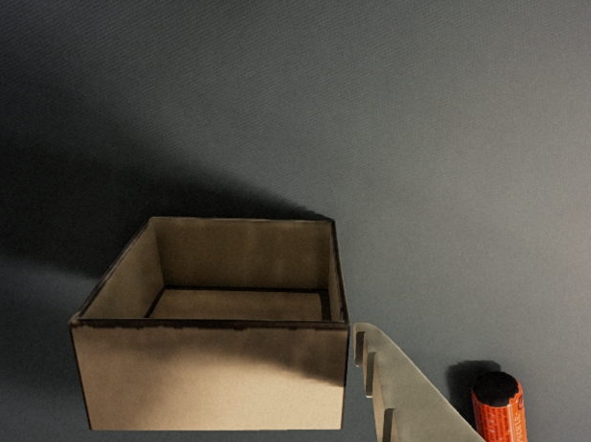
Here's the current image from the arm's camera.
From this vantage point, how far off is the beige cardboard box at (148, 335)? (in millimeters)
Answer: Looks like 114 mm.
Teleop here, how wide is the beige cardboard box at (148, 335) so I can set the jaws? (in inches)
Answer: Something like 2.6 in.
